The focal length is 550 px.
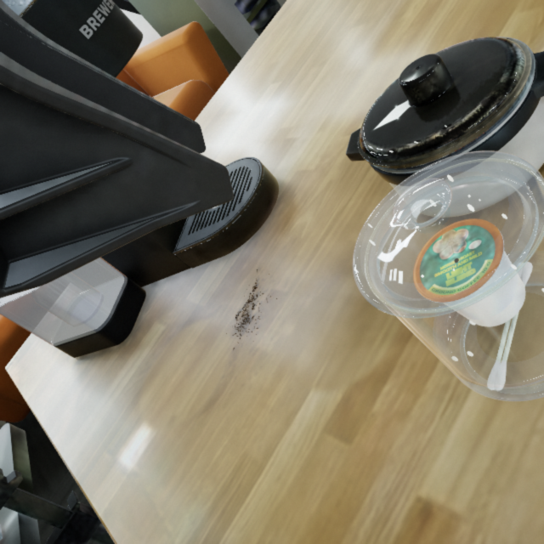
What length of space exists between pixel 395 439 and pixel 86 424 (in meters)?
0.354

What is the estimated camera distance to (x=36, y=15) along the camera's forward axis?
412mm

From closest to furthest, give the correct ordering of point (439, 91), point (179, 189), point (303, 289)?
point (179, 189)
point (439, 91)
point (303, 289)

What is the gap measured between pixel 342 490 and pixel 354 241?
0.202 metres

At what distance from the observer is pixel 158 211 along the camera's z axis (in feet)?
0.583

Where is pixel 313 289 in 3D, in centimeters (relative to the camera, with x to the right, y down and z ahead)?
(3.4, 1.4, 44.7)

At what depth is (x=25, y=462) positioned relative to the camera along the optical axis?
1.971 ft

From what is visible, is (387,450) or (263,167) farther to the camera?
(263,167)

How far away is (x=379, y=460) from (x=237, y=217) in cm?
29.5

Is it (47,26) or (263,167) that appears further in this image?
(263,167)

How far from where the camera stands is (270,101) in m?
0.746

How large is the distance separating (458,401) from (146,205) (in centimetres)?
21.6

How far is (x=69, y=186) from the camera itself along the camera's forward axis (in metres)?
0.158

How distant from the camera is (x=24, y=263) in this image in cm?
16.7

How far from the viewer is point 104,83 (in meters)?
0.206

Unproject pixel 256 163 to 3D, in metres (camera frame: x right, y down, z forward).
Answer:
(-0.017, -0.116, 0.583)

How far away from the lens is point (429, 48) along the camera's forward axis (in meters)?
0.557
